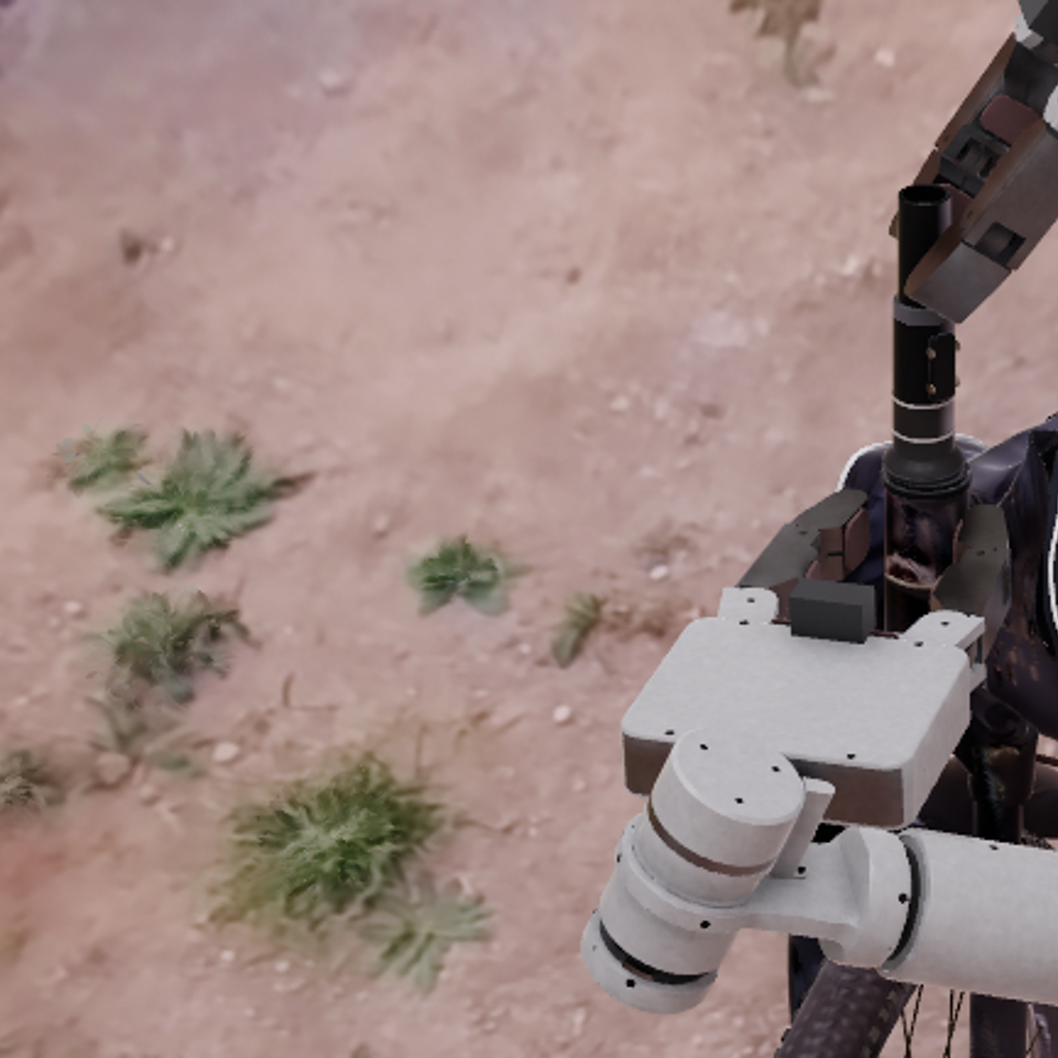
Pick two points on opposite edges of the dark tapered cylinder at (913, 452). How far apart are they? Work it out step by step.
Actual size ≈ 4.3 cm
Opposite edges: (884, 451), (962, 454)
Size in pixels = √((962 − 884)² + (454 − 451)²) = 78 px
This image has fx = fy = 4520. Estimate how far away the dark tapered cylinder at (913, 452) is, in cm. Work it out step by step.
Depth = focal length × actual size ÷ size in pixels = 4520 × 4.3 ÷ 78 = 249.2 cm
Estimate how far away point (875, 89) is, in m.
4.150
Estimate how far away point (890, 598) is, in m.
2.526
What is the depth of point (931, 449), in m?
2.476
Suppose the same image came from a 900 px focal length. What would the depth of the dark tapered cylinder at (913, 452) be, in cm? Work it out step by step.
Depth = focal length × actual size ÷ size in pixels = 900 × 4.3 ÷ 78 = 49.6 cm
